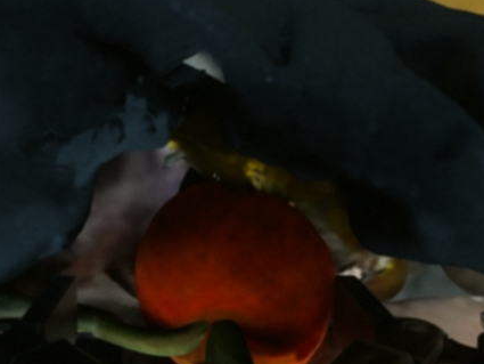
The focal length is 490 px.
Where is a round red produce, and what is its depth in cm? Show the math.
Location: (243, 264)
Endpoints: (137, 249), (329, 321)
Span in pixels = √((329 − 137)² + (321 − 249)²) = 205 px
True span ≈ 6.9 cm
Distance = focal length × true span ÷ span in pixels = 490 × 6.9 ÷ 205 = 16.5 cm
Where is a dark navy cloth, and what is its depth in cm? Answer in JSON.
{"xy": [14, 15], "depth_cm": 12.7}
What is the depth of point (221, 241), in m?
0.156
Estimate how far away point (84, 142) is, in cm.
16.8
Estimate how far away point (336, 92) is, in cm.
12.8
